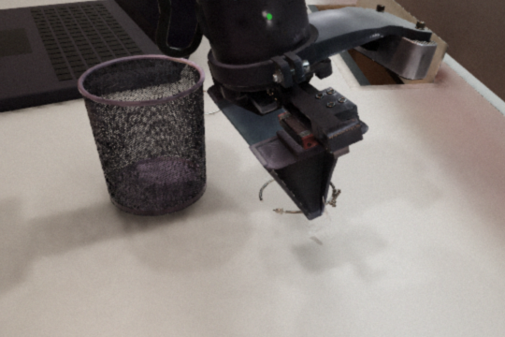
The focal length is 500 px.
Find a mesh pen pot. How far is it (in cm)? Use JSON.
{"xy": [145, 196], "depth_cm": 37.7}
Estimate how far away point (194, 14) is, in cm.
60.6
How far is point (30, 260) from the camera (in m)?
0.345
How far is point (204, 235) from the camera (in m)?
0.373
